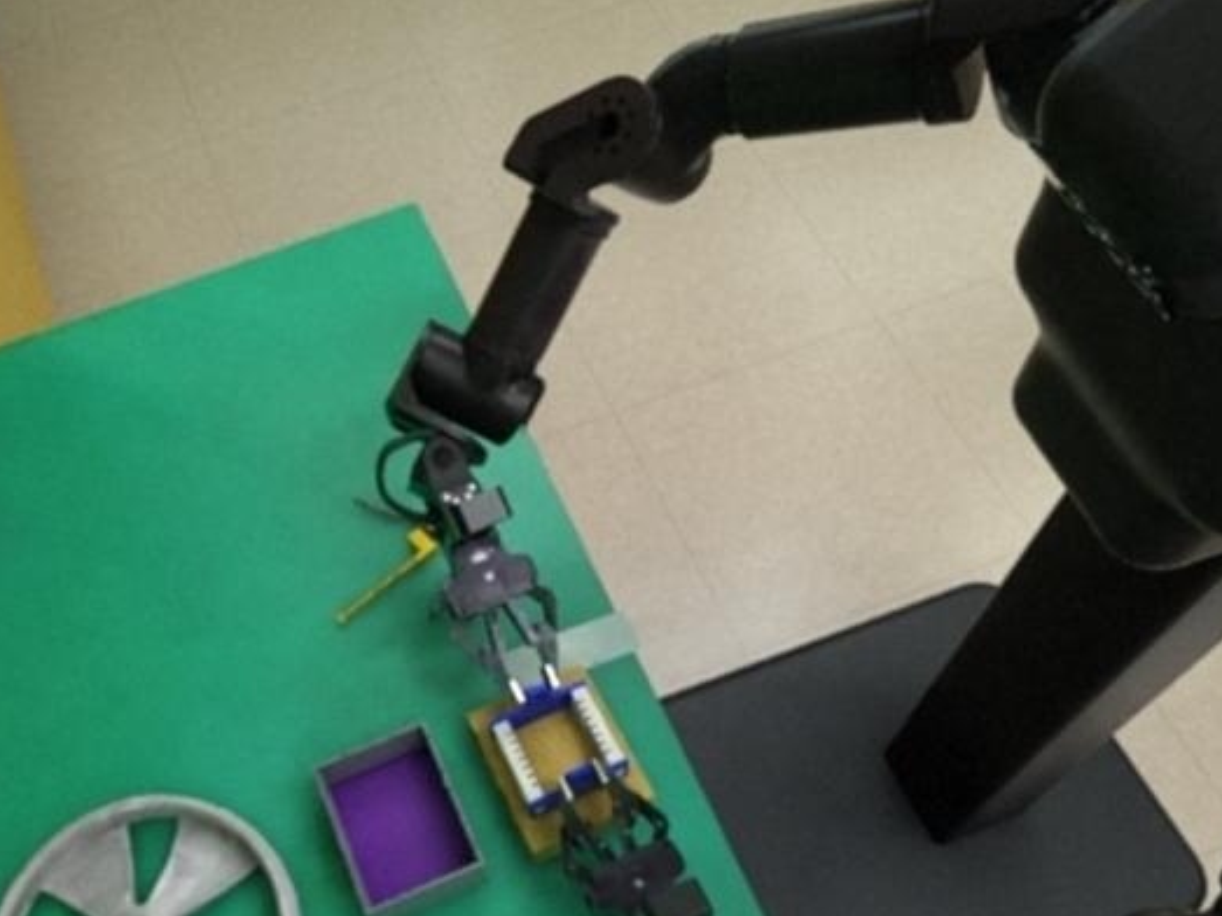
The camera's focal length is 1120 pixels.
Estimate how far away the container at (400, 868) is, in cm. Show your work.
Actual span ≈ 16.1 cm
Edge pixels: (365, 745), (432, 906)
Apparent span = √((432 - 365)² + (906 - 745)²) = 174 px
Depth = focal length · actual span / apparent span = 1120 · 16.1 / 174 = 103.6 cm
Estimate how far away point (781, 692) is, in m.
1.740
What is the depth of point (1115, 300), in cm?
68.9
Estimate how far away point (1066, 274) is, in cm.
72.5
